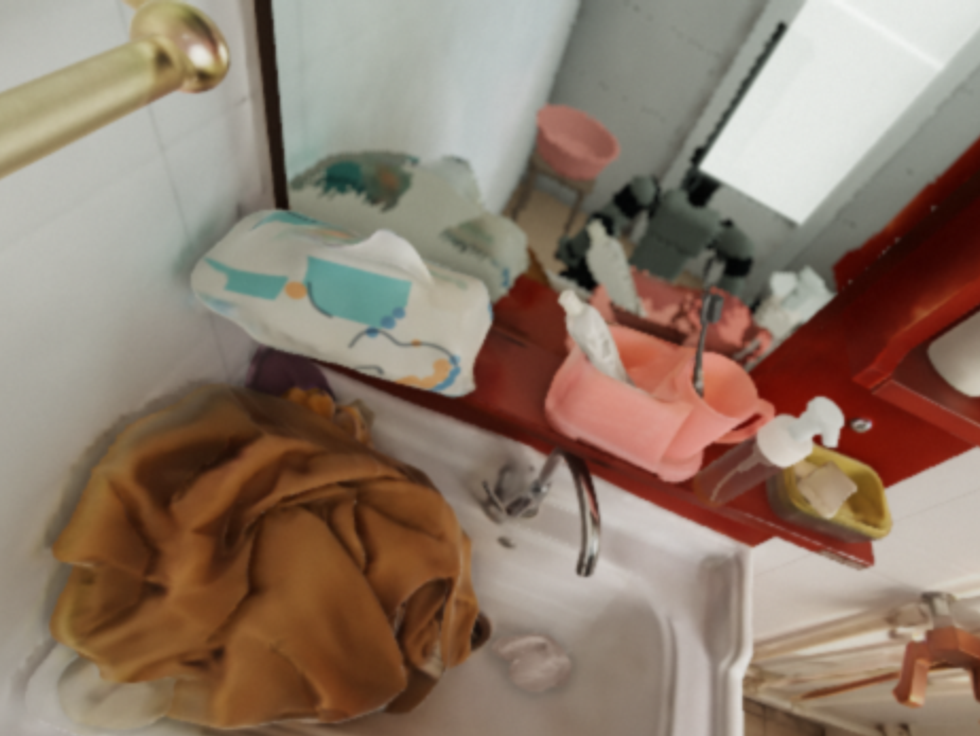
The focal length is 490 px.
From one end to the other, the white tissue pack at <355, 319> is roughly 0.266 m.
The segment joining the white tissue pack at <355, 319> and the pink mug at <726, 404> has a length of 0.383 m.
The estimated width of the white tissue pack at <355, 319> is 0.127 m.
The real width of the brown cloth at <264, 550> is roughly 0.427 m.
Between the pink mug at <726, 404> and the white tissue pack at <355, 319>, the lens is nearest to the white tissue pack.
